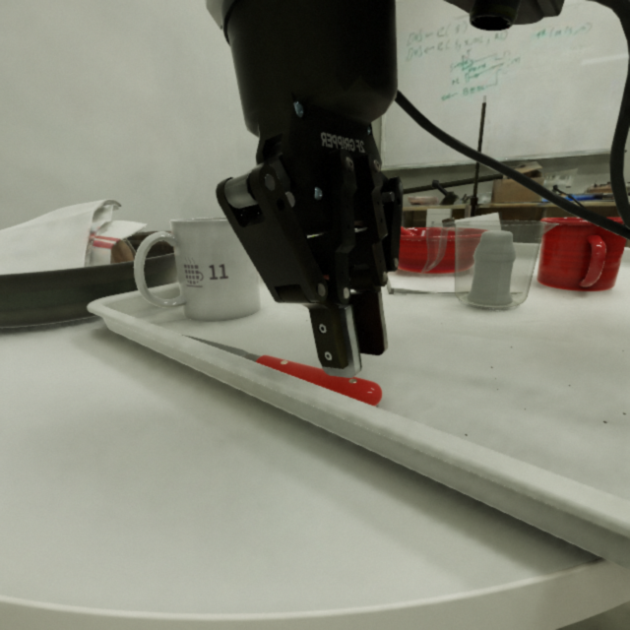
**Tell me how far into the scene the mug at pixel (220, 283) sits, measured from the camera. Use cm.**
I'd say 33.1 centimeters.

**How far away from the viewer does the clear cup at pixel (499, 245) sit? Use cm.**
It's roughly 32.3 centimeters from the lens.

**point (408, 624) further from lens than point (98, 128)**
no

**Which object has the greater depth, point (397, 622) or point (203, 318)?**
The farther one is point (203, 318).

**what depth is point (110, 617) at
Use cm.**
Looks like 10.3 centimeters.

